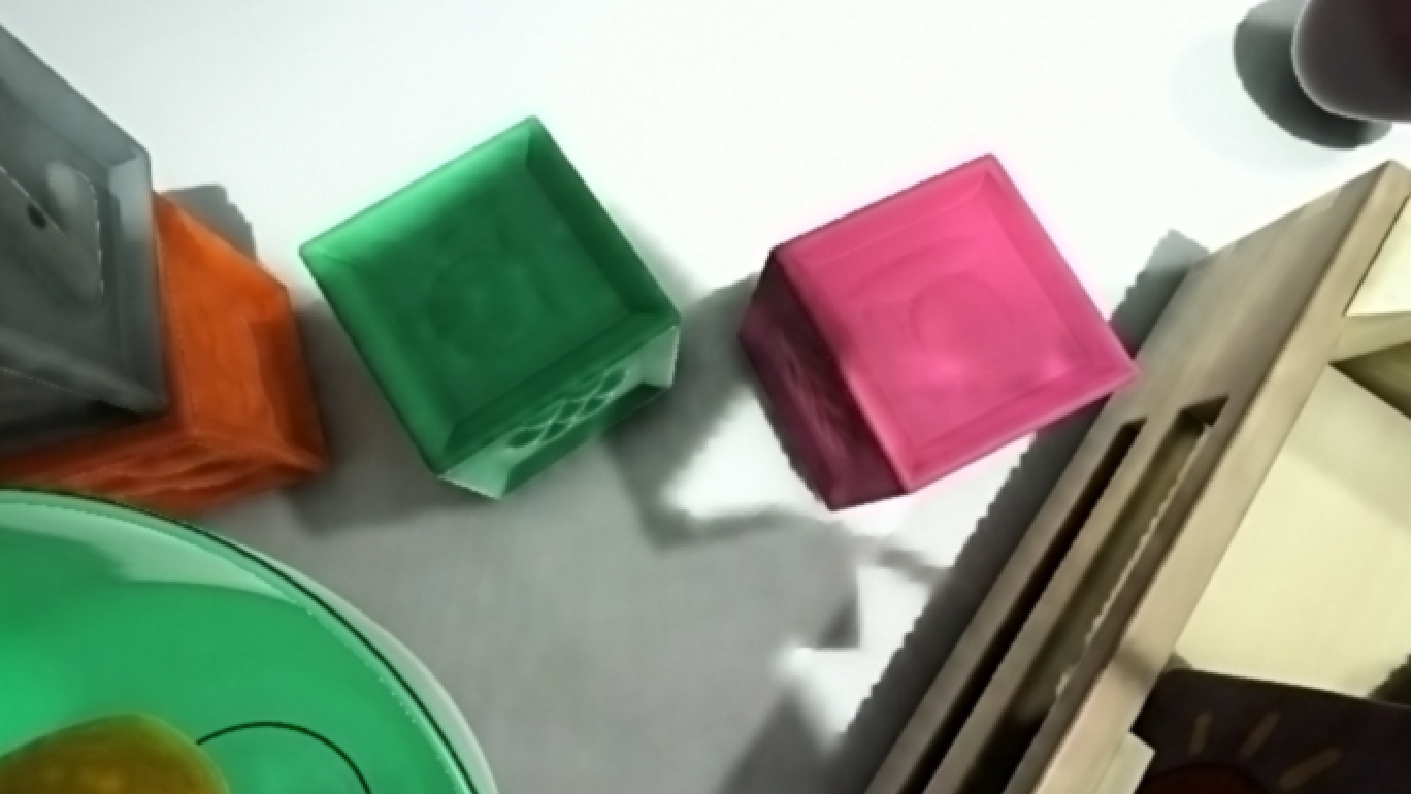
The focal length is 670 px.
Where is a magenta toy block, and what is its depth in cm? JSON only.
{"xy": [954, 285], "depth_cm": 13.3}
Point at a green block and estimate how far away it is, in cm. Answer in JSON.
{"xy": [502, 277], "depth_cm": 13.2}
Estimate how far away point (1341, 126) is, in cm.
20.8
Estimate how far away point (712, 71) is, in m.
0.20
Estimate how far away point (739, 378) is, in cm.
18.2
